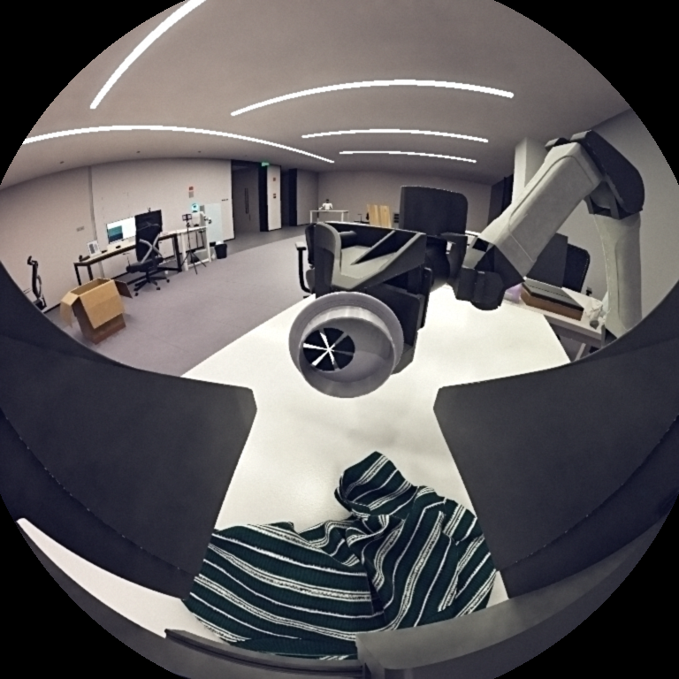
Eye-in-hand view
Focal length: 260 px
Query: what depth is the point at 422,514 at
A rough figure will do. Reply in plain English.
Result: It's roughly 17cm from the lens.
Query: depth from camera for the shallow brown box at 550,304
A rough figure will do. Reply in plain English.
Result: Roughly 69cm from the viewpoint.
Query: Less than 8cm between the lens and the point at 479,426? Return a boolean.
Result: True
Query: Which one is more in the foreground, the point at 386,423 or the point at 361,514? Reply in plain English.
Result: It looks like the point at 361,514 is nearer.
Query: Tell me the distance from the viewpoint to the point at 441,306. A rough figure will do. Reply in plain English.
Result: Close to 66cm.
Query: Distance of the point at 386,423 relative to the shallow brown box at 550,304? A rough figure will do. Reply in plain English.
Result: roughly 81cm
Query: In this picture, how far from the camera is the point at 228,514? A rough figure will do. Reply in plain English.
Result: Depth: 19cm.
Query: Distance of the point at 247,506 from the lens? A rough figure will do. Reply in plain English.
Result: Maybe 21cm.
